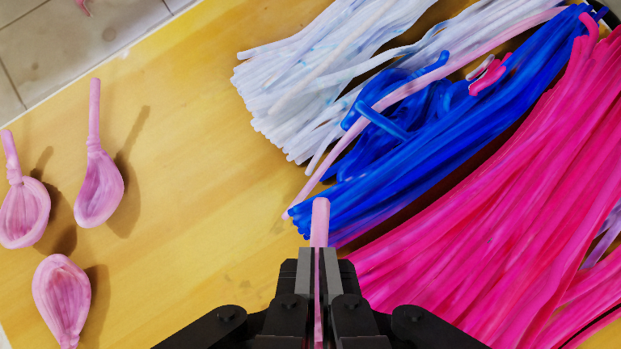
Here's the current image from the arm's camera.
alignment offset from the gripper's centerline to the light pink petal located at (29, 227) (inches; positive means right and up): -9.5, -2.0
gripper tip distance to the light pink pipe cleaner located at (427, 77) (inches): 8.1
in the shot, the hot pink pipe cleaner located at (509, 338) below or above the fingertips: below
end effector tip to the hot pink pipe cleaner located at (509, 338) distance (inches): 5.5
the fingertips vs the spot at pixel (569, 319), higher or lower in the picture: higher
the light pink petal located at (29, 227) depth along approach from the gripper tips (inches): 6.4
